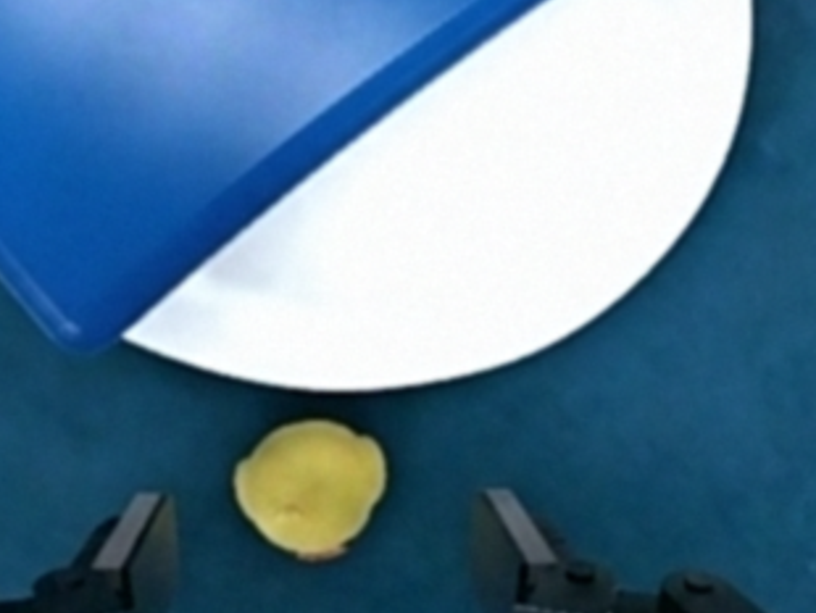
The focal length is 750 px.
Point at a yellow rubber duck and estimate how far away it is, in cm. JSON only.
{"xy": [325, 480], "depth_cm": 16.6}
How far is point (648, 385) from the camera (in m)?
0.19
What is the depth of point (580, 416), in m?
0.19
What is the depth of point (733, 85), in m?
0.15
